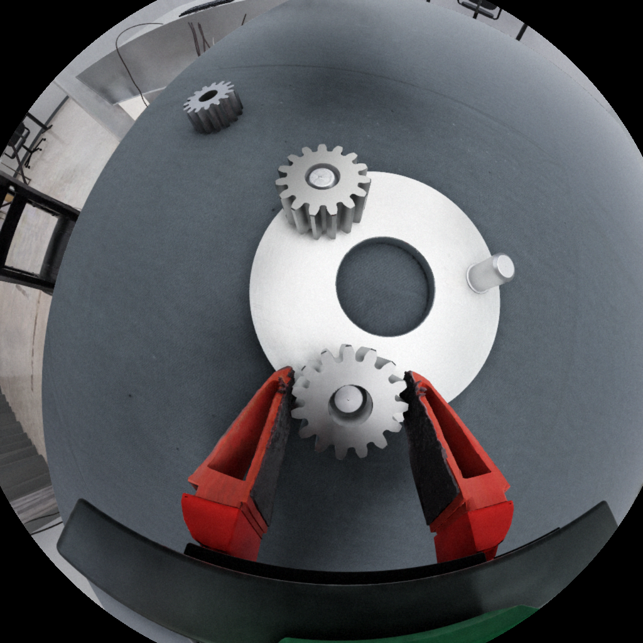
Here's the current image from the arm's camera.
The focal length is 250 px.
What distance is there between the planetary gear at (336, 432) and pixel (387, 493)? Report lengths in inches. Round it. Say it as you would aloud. Three inches
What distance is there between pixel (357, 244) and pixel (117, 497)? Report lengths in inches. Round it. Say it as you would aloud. Eleven inches
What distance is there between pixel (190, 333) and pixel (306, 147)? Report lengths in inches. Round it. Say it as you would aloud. Five inches
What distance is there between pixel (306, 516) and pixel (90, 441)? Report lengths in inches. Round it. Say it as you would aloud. Seven inches
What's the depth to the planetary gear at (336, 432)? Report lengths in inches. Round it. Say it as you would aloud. Three inches
